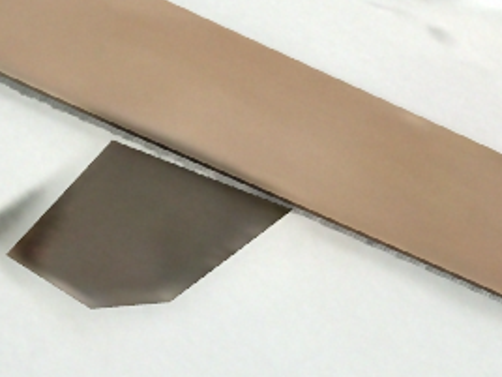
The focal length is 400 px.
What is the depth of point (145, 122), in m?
0.160
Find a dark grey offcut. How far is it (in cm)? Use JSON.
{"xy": [77, 244], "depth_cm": 14.3}
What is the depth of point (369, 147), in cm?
17.6
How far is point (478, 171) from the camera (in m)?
0.183
